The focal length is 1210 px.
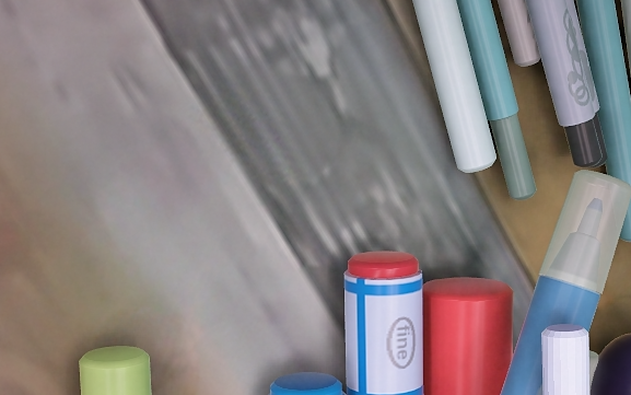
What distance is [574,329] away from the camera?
21.8 cm

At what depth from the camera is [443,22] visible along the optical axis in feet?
0.798

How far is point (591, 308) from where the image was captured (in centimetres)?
22.8

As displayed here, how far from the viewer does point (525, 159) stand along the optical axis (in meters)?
0.258

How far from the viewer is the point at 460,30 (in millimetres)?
246

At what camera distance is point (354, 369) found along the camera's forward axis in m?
0.242

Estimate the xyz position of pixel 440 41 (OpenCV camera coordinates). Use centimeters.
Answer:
(2.5, -3.1, 24.4)

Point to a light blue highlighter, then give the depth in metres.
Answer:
[581,242], 0.227 metres

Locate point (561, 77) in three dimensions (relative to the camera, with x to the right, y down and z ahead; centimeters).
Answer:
(5.2, -2.5, 25.3)

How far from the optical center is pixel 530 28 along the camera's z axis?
10.02 inches

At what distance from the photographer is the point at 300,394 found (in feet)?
0.763

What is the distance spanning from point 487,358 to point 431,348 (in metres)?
0.012

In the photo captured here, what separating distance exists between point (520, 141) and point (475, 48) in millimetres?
22

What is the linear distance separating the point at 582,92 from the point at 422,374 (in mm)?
68
